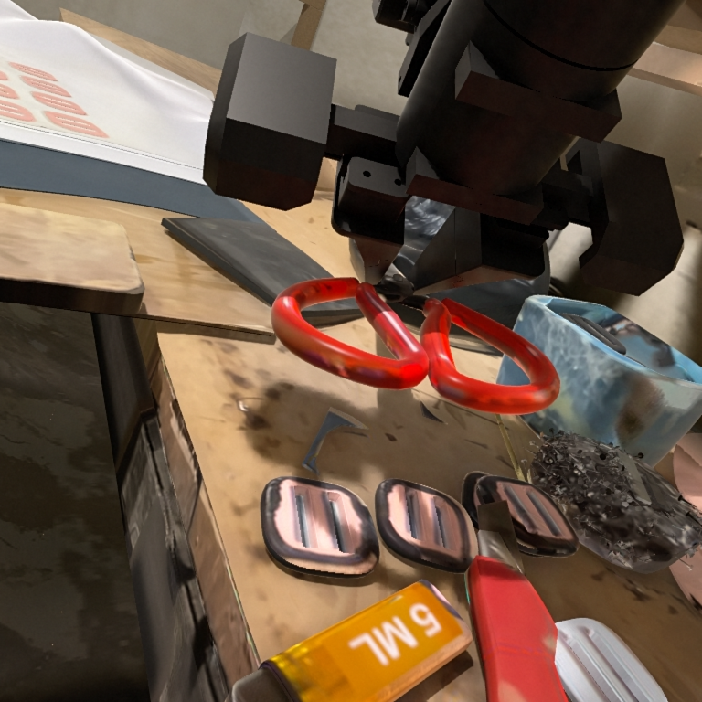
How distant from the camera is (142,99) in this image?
684mm

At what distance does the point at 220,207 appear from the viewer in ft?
1.566

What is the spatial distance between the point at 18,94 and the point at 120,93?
7.76 inches

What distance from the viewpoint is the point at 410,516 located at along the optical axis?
0.246 meters

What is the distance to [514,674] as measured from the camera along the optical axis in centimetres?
17.9

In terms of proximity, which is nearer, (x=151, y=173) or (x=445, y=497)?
(x=445, y=497)

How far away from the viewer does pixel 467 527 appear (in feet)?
0.819

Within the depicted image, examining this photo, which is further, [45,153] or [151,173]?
[151,173]

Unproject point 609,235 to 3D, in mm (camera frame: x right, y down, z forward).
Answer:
(97, -44, 221)

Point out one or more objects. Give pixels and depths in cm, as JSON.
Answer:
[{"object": "red-handled scissors", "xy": [375, 309], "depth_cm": 23.5}, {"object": "black square slab", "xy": [273, 254], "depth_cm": 41.6}, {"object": "long wooden plank", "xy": [97, 260], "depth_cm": 27.5}]

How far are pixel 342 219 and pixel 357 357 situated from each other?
6.9 centimetres

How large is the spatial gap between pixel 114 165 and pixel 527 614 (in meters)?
0.413

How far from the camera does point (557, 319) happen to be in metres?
0.353

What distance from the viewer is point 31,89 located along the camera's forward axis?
0.507 meters

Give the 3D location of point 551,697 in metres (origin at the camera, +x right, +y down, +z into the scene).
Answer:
(0.060, 0.104, 0.176)

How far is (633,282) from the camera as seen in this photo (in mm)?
237

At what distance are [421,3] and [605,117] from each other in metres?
0.087

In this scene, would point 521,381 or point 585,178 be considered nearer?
point 585,178
